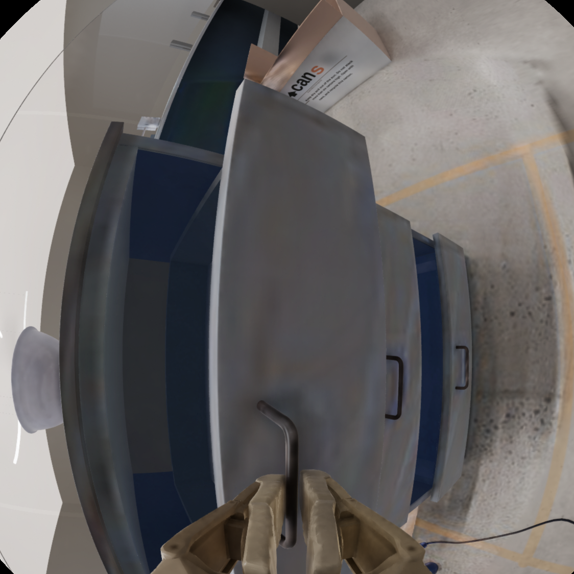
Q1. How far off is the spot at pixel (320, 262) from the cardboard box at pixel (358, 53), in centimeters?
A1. roughly 128 centimeters

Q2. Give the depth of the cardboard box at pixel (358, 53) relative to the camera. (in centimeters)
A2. roughly 88 centimeters

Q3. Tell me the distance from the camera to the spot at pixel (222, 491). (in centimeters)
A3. roughly 13 centimeters

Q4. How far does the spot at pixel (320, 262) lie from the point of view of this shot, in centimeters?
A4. roughly 19 centimeters

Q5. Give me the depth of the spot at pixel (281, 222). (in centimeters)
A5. roughly 18 centimeters

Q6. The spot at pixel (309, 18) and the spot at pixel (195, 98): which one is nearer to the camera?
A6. the spot at pixel (309, 18)

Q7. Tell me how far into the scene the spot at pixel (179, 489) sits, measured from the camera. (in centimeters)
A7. roughly 45 centimeters

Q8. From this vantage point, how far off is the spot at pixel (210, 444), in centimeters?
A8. roughly 52 centimeters

